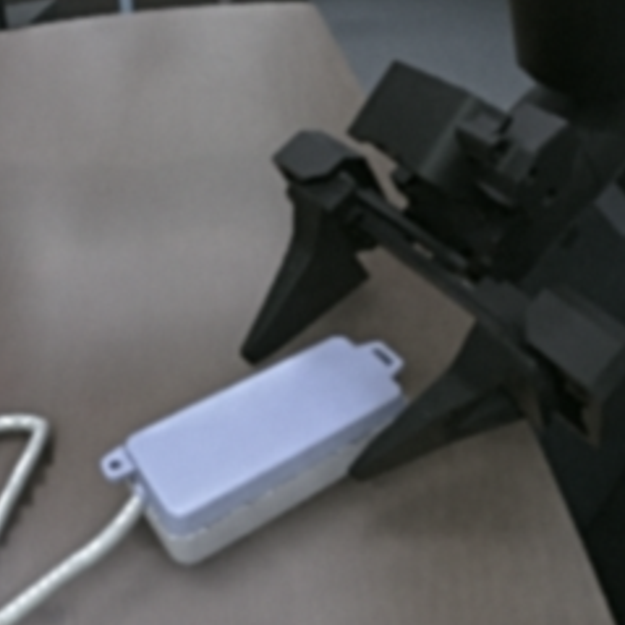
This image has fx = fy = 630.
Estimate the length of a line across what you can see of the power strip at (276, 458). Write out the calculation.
True span ≈ 5.2 cm
Edge pixels: (234, 384), (300, 500)
Span in pixels = √((300 - 234)² + (500 - 384)²) = 133 px
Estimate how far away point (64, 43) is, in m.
0.700
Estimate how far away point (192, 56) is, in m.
0.646
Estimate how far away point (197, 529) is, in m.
0.208
